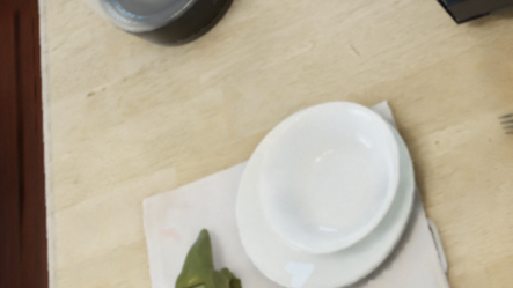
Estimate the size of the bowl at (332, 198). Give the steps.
True size: about 13.6 cm
Edge pixels: (273, 232), (384, 121)
Size in pixels = sqrt((384 - 273)^2 + (232 - 121)^2) = 157 px
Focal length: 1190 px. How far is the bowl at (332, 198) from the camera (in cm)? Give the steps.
Depth = focal length * true size / size in pixels = 1190 * 13.6 / 157 = 103.1 cm
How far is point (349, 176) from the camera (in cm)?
104.9
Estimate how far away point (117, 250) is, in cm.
118.0
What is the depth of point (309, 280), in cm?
101.8
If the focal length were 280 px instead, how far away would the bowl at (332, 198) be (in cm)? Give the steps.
Depth = focal length * true size / size in pixels = 280 * 13.6 / 157 = 24.3 cm
